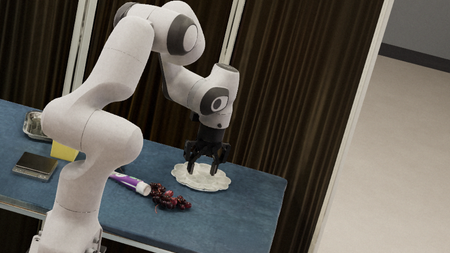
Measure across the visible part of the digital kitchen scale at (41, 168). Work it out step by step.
Physical size ≈ 10.2 cm
Opposite edges: (17, 162), (53, 171)
Size in pixels = sqrt((53 - 17)^2 + (171 - 162)^2) = 37 px
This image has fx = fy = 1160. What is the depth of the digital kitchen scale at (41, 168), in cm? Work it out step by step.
Distance = focal length * physical size / size in pixels = 1160 * 10.2 / 37 = 319.8 cm
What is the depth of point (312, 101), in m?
3.49
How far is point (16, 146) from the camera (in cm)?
337.4
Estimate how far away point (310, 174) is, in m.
3.54
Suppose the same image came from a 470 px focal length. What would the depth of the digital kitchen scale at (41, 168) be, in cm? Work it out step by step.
Distance = focal length * physical size / size in pixels = 470 * 10.2 / 37 = 129.6 cm
